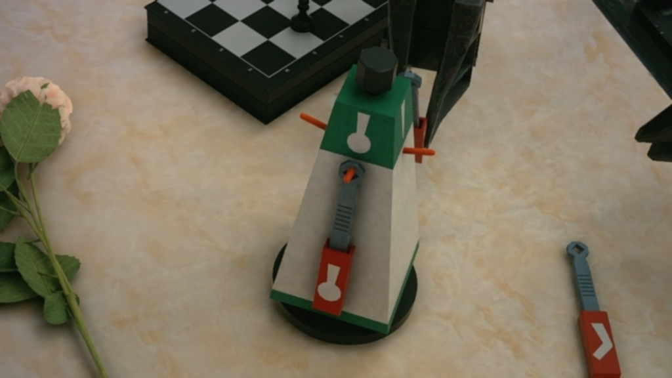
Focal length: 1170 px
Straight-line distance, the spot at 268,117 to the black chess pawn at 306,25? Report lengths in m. 0.095 m
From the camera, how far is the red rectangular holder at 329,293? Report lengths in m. 0.832 m
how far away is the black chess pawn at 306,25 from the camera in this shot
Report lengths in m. 1.055 m
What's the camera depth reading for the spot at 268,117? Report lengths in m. 1.027 m
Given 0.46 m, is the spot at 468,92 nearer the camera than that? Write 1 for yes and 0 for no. 0
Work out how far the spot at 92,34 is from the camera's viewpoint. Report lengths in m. 1.091 m
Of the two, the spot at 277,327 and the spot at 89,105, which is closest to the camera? the spot at 277,327
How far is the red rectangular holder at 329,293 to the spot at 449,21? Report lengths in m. 0.243 m
